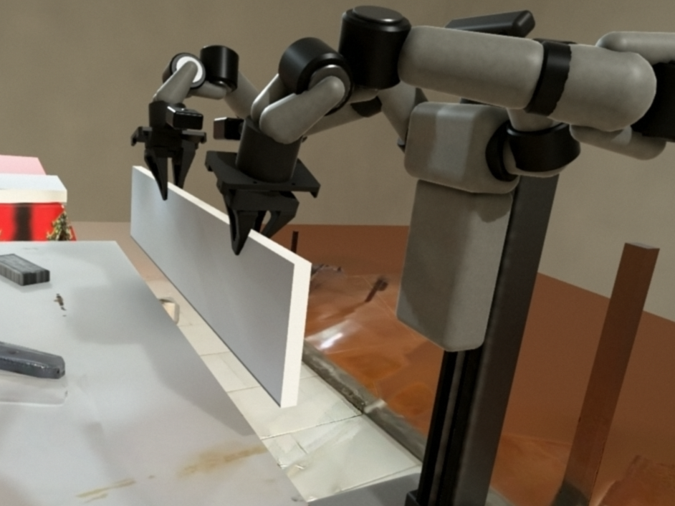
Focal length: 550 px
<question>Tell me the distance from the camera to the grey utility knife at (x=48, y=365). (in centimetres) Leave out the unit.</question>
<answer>59.4</answer>
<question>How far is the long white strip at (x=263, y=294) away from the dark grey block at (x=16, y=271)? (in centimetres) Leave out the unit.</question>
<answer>54.2</answer>
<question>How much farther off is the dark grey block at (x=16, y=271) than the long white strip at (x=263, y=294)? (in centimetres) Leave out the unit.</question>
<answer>32.6</answer>
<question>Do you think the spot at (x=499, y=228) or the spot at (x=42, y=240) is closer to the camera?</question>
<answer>spot at (x=499, y=228)</answer>
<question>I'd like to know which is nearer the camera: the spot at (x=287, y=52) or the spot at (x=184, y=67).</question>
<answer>spot at (x=287, y=52)</answer>
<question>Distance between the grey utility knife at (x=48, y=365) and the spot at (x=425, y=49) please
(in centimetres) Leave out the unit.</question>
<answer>50.9</answer>
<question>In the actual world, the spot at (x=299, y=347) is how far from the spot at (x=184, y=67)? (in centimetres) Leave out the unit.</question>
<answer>52.9</answer>
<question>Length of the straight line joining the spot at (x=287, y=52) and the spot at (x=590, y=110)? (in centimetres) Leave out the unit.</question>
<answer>27.3</answer>
